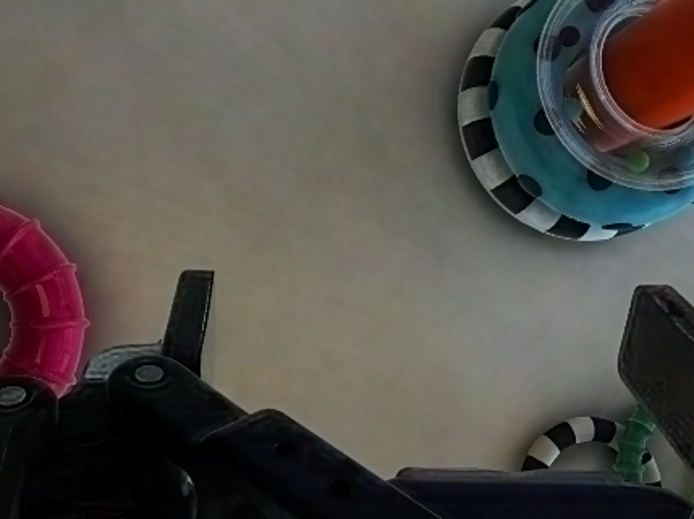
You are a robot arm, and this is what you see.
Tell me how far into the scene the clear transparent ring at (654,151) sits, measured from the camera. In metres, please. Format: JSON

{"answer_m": 0.273}

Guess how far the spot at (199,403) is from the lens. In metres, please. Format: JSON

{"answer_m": 0.109}

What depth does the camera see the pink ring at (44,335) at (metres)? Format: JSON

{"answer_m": 0.272}

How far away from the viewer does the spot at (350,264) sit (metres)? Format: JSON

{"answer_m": 0.324}

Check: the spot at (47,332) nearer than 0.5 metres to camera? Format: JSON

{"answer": true}

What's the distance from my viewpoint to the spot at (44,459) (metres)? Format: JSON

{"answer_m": 0.107}

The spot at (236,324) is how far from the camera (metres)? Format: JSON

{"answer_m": 0.313}

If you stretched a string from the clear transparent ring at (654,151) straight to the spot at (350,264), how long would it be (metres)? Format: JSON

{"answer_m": 0.119}

